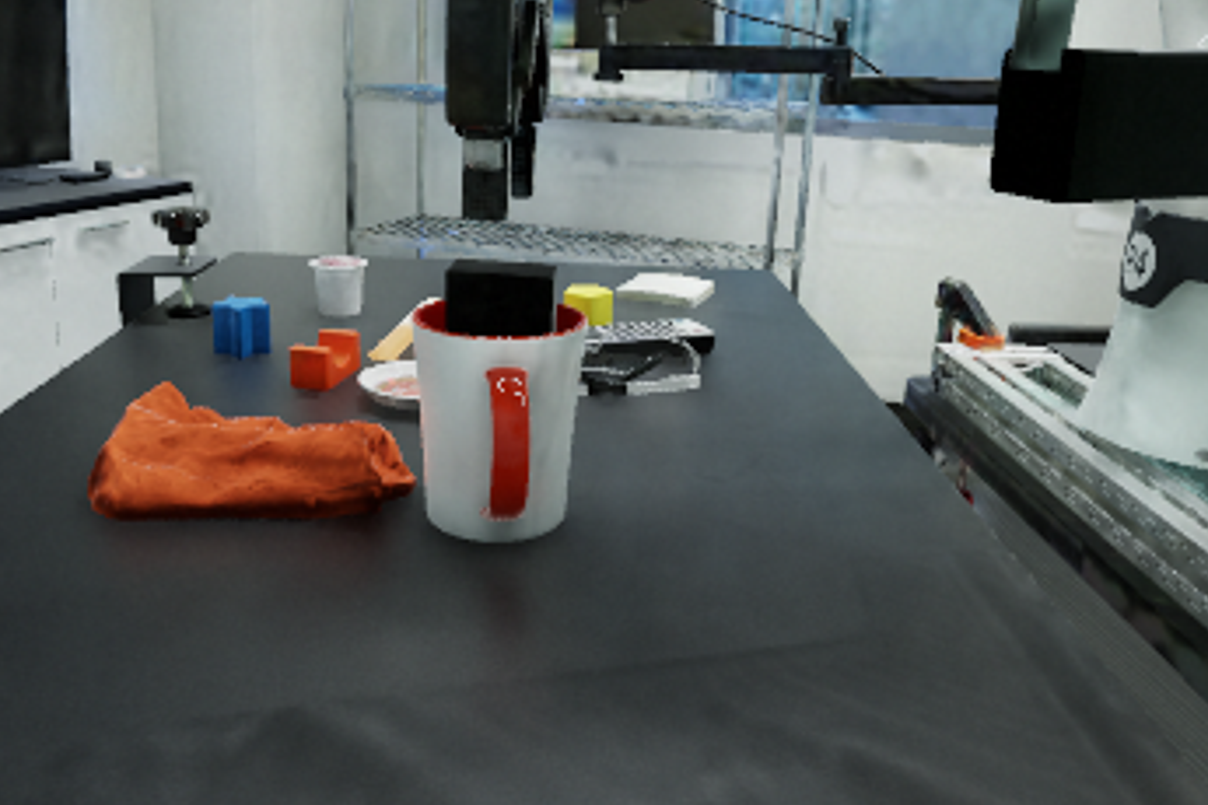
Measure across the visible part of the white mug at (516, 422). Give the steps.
Actual size ≈ 7.7 cm
Edge pixels: (420, 420), (573, 424)
Size in the image = sqrt((573 - 420)^2 + (424 - 420)^2) = 153 px
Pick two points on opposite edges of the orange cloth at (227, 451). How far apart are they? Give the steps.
Actual size ≈ 16.0 cm
Edge pixels: (101, 451), (399, 451)
Size in the image = 399 - 101 = 298 px
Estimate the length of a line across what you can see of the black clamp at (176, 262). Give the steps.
Actual size ≈ 7.2 cm
Edge pixels: (130, 267), (216, 259)
Size in the image = sqrt((216 - 130)^2 + (267 - 259)^2) = 86 px
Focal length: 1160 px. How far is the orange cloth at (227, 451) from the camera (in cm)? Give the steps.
Distance = focal length * actual size / size in the image = 1160 * 16.0 / 298 = 62.3 cm
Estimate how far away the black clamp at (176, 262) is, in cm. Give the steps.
Distance = focal length * actual size / size in the image = 1160 * 7.2 / 86 = 97.1 cm
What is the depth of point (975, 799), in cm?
40.2
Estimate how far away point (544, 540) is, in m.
0.593
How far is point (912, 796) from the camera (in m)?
0.403
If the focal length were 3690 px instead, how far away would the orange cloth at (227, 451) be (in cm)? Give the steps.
Distance = focal length * actual size / size in the image = 3690 * 16.0 / 298 = 198.1 cm
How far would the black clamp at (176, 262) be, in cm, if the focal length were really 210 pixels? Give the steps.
Distance = focal length * actual size / size in the image = 210 * 7.2 / 86 = 17.6 cm
